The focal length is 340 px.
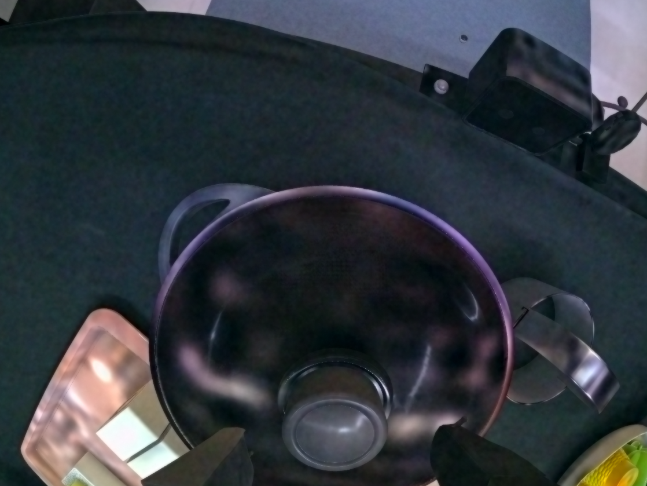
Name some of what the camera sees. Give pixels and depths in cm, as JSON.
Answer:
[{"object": "dark pot lid", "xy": [401, 325], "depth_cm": 8.9}, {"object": "grey biscuit cutter", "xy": [540, 380], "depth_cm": 14.4}]

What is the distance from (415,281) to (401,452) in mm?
56

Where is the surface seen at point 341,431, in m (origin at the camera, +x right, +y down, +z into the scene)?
(0.004, 0.045, 0.073)

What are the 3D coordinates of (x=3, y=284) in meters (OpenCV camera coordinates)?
(-0.222, 0.028, 0.164)

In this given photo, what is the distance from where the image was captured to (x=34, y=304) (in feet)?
0.540

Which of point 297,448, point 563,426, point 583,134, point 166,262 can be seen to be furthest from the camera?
point 563,426

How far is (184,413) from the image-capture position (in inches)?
3.67

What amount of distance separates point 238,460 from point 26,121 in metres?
0.228

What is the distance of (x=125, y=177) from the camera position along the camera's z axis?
154 mm

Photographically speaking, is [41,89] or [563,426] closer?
[41,89]

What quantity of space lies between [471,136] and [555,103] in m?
0.052

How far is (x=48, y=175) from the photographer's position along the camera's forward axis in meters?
0.154

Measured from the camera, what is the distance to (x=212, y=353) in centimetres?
9.0

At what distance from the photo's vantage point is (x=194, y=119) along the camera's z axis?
0.150m

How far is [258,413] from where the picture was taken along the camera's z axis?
0.296ft

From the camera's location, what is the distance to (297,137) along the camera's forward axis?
15.1cm

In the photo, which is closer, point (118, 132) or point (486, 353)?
point (486, 353)

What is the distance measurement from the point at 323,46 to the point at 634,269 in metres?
0.229
